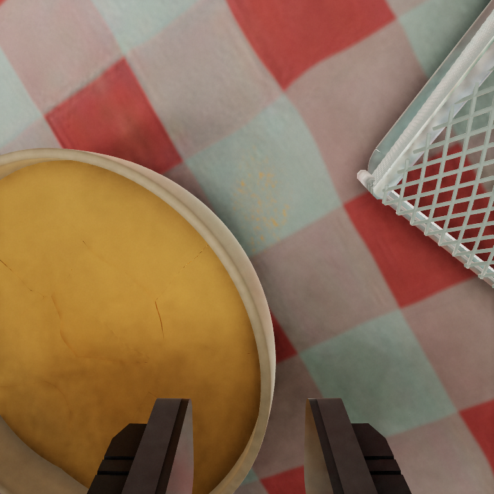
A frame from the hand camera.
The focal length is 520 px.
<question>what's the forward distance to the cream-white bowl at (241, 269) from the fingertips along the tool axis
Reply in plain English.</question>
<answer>Looking down the gripper's axis, the fingertips are behind the cream-white bowl at (241, 269) by 0.034 m.</answer>
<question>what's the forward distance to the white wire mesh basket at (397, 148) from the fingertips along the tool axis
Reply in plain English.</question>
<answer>Looking down the gripper's axis, the fingertips are behind the white wire mesh basket at (397, 148) by 0.055 m.</answer>
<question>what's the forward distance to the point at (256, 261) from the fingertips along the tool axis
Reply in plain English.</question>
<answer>Looking down the gripper's axis, the fingertips are behind the point at (256, 261) by 0.089 m.</answer>
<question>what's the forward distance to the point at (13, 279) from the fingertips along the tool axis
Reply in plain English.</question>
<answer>Looking down the gripper's axis, the fingertips are behind the point at (13, 279) by 0.063 m.</answer>
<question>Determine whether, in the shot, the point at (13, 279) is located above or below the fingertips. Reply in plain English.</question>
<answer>In the shot, the point at (13, 279) is above the fingertips.</answer>
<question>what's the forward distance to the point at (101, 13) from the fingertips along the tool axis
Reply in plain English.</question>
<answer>Looking down the gripper's axis, the fingertips are behind the point at (101, 13) by 0.104 m.</answer>
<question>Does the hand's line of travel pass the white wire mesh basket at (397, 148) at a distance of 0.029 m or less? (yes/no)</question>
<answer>no</answer>
